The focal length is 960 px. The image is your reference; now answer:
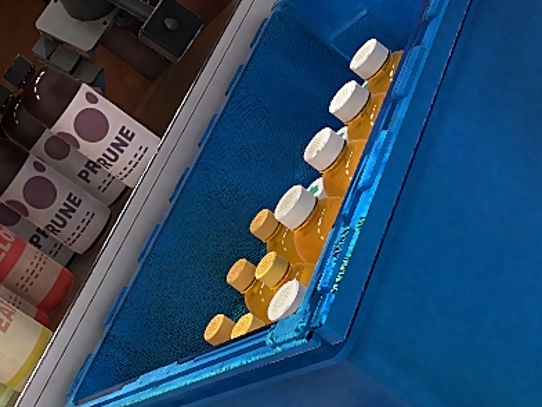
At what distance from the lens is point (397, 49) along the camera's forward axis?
1.145m

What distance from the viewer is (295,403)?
0.675 metres

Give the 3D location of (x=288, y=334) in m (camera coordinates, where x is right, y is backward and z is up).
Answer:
(0.010, -0.567, -0.077)

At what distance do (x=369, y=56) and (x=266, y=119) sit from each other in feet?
0.471

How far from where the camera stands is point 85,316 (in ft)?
3.081

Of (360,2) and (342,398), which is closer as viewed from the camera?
(342,398)

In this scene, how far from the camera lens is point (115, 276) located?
971mm

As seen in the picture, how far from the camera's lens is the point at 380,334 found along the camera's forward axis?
60.4cm

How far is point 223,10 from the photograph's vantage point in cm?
134.8

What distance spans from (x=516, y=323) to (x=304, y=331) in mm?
197

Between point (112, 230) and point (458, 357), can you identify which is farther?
point (112, 230)

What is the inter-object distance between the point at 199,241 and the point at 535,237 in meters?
0.381

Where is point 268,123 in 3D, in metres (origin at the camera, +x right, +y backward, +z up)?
(-0.003, -1.101, 0.091)

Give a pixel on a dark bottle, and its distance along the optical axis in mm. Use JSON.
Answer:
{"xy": [105, 122], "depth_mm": 1034}

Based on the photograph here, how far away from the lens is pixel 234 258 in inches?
39.88

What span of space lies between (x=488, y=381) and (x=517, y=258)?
10.1 cm

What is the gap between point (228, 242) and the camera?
1.016m

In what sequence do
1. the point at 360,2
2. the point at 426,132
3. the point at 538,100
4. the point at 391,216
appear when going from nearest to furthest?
the point at 391,216 < the point at 426,132 < the point at 538,100 < the point at 360,2
